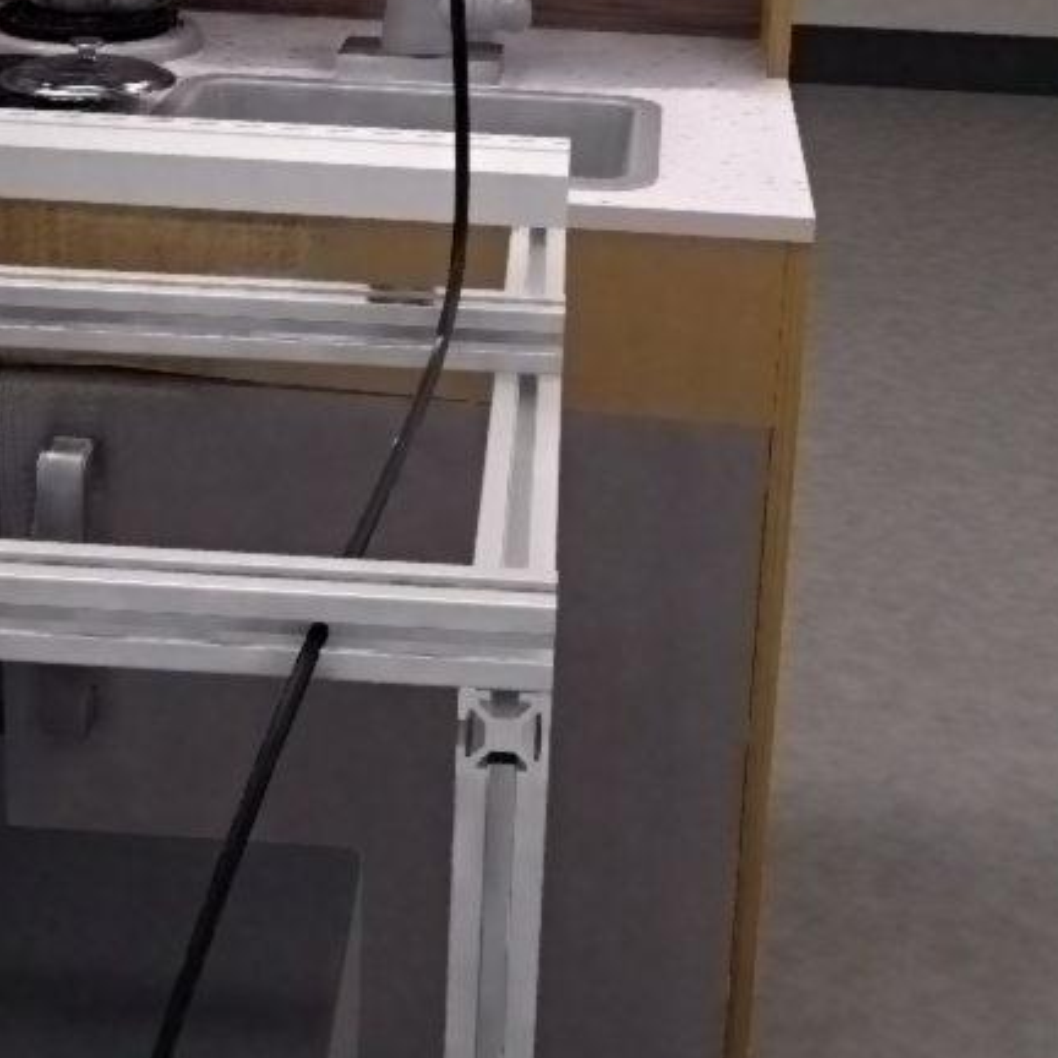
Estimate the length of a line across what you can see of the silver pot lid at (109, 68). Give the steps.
Actual span ≈ 8.4 cm
Endpoints: (4, 68), (168, 68)
Span in the image = 168 − 4 = 164 px
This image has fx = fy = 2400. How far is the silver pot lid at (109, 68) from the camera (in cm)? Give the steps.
Depth = focal length × actual span / span in the image = 2400 × 8.4 / 164 = 122.9 cm
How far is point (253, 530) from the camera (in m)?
1.170
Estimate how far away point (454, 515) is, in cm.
115.8
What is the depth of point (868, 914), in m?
1.653
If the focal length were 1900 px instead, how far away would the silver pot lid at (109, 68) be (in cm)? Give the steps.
Depth = focal length × actual span / span in the image = 1900 × 8.4 / 164 = 97.3 cm
